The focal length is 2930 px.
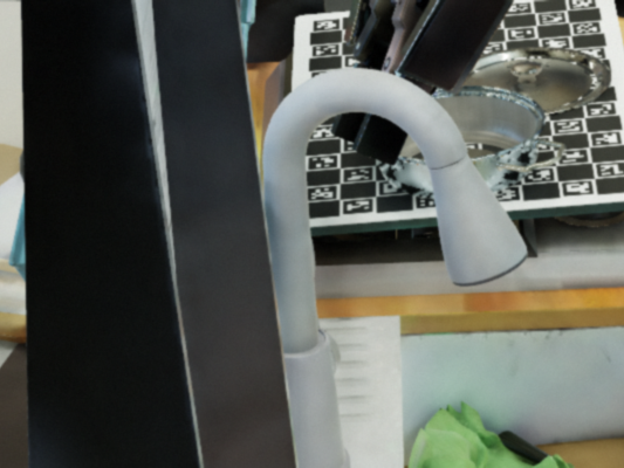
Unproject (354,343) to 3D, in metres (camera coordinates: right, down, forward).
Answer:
(0.022, 0.058, 1.548)

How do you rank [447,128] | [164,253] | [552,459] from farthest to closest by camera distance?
[552,459]
[447,128]
[164,253]

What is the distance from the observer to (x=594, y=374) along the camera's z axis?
1.585 m

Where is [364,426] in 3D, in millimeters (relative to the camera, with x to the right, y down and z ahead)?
(26, 97, 1470)

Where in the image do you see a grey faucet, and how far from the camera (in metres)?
[470,231], 1.324 metres

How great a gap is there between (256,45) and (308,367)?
52.9 centimetres

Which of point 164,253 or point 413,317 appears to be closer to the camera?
point 164,253

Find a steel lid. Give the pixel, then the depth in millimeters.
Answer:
(543, 83), 1715 millimeters

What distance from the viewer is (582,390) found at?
1.590m

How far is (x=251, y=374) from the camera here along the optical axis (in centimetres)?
120.4

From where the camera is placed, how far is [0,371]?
2695mm

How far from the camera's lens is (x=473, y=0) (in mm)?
1346

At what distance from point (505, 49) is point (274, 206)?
0.449 meters

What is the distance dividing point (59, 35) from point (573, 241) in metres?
0.859

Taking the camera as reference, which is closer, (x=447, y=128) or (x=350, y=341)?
(x=447, y=128)

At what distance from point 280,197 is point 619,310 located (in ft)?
0.941

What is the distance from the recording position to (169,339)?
81.5 centimetres

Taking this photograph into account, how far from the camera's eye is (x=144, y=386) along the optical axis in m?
0.822

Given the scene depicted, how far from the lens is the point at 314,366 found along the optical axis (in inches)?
54.59
